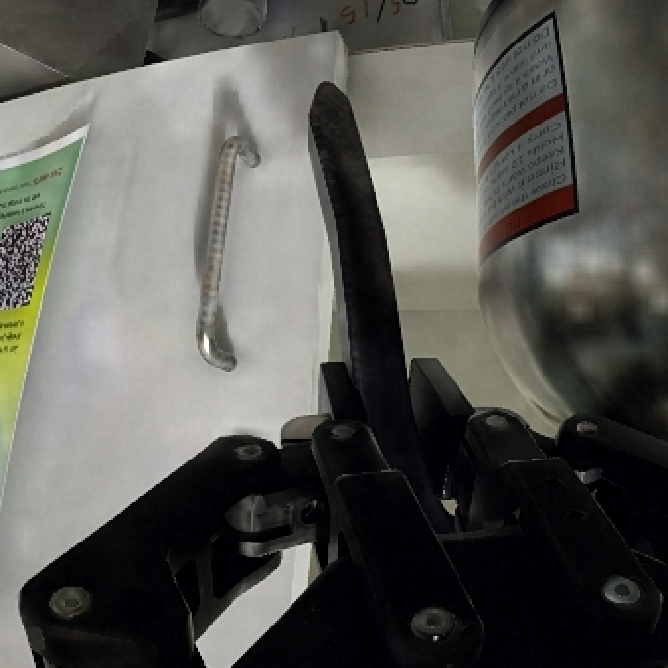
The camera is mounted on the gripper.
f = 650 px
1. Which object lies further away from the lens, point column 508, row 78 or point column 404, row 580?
Point column 508, row 78.
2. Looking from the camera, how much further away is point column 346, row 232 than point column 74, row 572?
7.5 cm.
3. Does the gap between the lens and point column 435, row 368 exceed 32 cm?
No.
